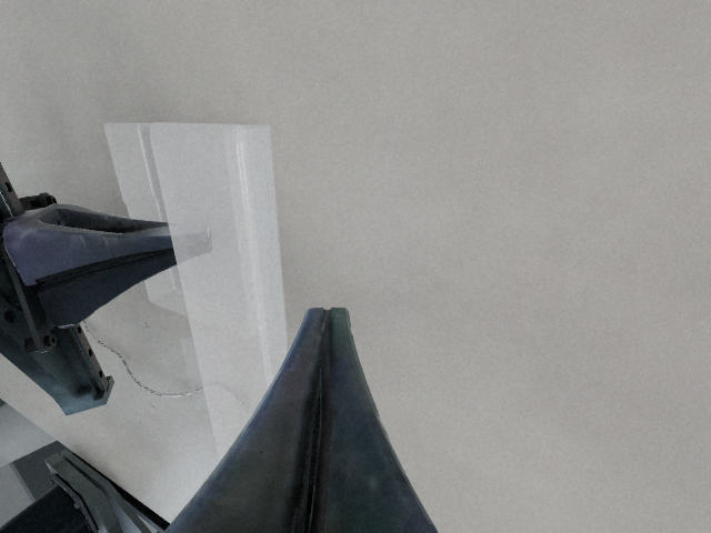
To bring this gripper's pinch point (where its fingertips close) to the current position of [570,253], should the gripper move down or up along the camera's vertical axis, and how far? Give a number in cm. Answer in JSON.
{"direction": "up", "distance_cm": 2.3}

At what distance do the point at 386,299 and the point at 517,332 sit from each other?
55 millimetres

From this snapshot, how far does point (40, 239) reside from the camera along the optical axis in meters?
0.14

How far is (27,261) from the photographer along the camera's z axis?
0.439ft

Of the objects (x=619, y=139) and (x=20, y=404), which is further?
(x=20, y=404)

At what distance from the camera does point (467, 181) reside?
0.12m

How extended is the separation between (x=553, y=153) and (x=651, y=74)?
0.091 feet

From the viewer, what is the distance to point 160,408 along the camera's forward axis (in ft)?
1.04

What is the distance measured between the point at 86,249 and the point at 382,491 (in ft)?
0.53

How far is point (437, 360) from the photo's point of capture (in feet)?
0.49

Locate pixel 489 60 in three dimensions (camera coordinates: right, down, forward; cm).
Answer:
(4.2, -6.4, 10.4)

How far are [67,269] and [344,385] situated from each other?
0.15m

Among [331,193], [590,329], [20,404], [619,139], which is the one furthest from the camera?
[20,404]

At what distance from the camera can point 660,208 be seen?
97 millimetres

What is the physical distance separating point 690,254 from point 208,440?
0.34m

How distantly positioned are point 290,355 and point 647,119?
0.374 ft

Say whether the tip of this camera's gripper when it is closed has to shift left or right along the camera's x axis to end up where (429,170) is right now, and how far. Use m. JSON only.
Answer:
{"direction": "right", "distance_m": 0.035}

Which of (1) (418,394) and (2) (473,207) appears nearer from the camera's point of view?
(2) (473,207)

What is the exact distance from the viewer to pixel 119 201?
0.751ft

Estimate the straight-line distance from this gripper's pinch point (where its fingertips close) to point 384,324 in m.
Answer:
0.06

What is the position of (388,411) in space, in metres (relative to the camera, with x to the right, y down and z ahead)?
(0.017, 0.077, 0.177)

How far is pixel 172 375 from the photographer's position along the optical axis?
28.2 cm

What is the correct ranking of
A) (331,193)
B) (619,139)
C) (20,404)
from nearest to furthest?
(619,139), (331,193), (20,404)

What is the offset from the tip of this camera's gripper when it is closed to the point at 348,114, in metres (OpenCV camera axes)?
(0.005, -0.078, 0.033)

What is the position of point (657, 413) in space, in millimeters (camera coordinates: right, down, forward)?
(105, 51, 116)

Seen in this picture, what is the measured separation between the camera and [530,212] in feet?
0.37

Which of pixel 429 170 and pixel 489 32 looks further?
pixel 429 170
